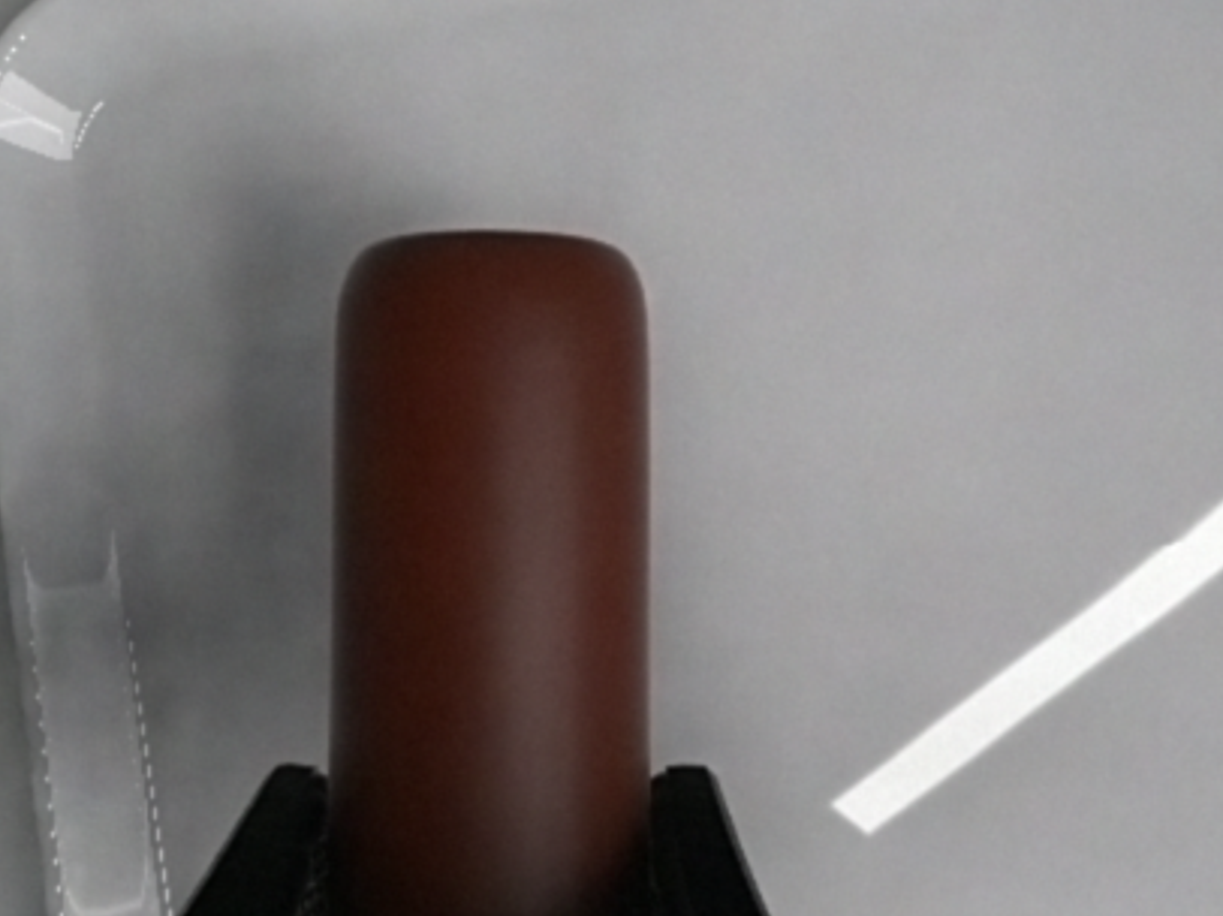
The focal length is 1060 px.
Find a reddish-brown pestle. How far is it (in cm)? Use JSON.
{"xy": [507, 583], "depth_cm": 8.9}
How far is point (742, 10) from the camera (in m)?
0.143
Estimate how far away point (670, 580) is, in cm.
14.2
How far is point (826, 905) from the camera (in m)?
0.140
